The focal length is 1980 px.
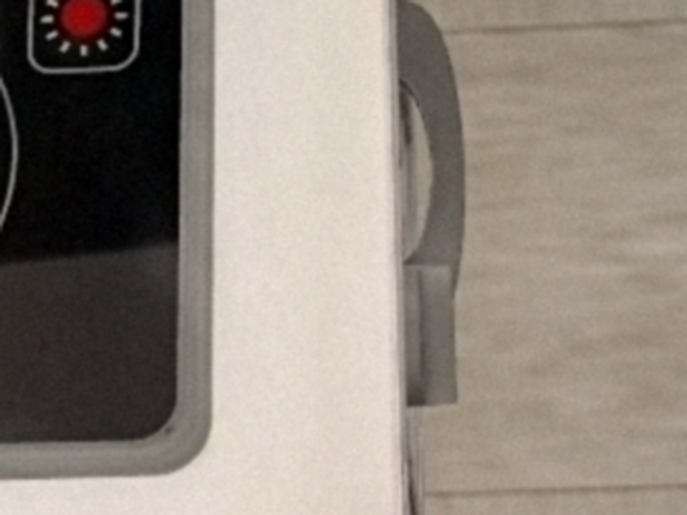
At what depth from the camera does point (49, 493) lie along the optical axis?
0.480 metres

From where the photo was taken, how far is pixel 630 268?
47.69 inches

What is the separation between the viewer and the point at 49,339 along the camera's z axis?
1.608 feet

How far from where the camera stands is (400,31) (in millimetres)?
685

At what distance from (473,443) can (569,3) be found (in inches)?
11.79

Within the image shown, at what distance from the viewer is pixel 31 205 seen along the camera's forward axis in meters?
0.503

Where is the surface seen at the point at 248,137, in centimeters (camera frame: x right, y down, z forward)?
(-2.4, -3.1, 51.1)

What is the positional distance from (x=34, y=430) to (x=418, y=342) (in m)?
0.110

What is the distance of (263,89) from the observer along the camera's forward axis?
51.5 centimetres

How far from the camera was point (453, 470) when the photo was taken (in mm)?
1174

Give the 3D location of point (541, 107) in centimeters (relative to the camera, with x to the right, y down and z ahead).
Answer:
(12.5, -9.5, 125.4)

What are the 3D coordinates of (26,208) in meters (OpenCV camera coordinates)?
(-0.080, -0.012, 0.503)

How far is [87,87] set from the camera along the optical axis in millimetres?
514

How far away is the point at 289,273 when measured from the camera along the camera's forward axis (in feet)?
1.628

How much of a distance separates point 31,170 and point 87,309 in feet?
0.136
